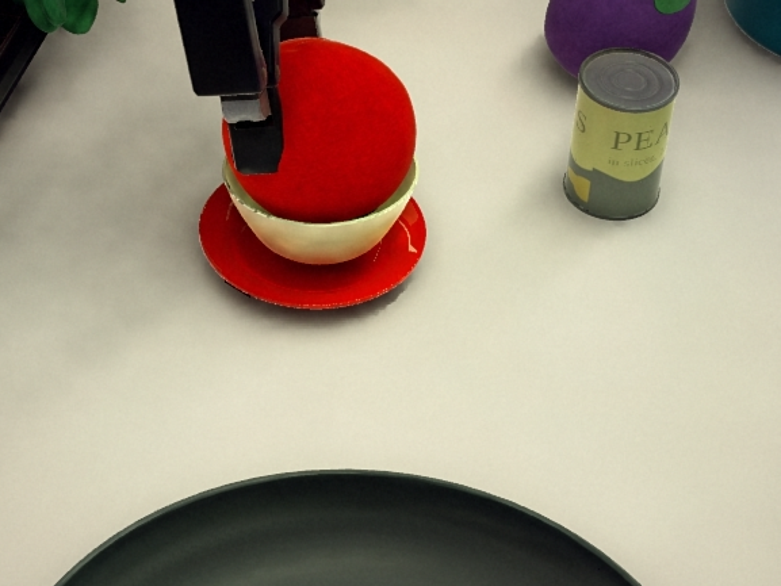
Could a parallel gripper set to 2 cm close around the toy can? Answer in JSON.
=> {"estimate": false}
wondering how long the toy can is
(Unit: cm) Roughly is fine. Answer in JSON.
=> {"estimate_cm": 8}
